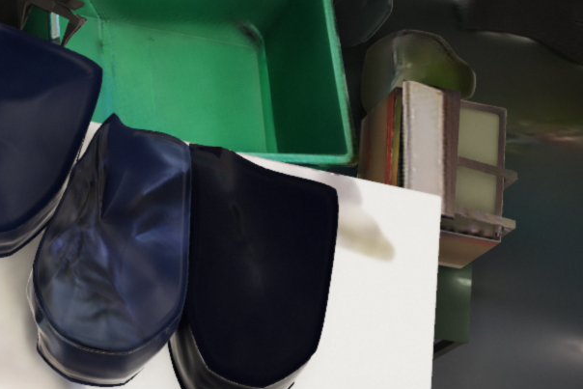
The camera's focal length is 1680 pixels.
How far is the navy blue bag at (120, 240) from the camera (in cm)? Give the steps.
Real size ≈ 50.6 cm
Endpoints: (80, 384), (152, 130)
Size in pixels = √((152 - 80)² + (384 - 130)²) = 264 px
Depth = focal length · real size / size in pixels = 1680 · 50.6 / 264 = 322.0 cm
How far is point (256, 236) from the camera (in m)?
3.26
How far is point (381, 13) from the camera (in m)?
4.30
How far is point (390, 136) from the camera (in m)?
3.88
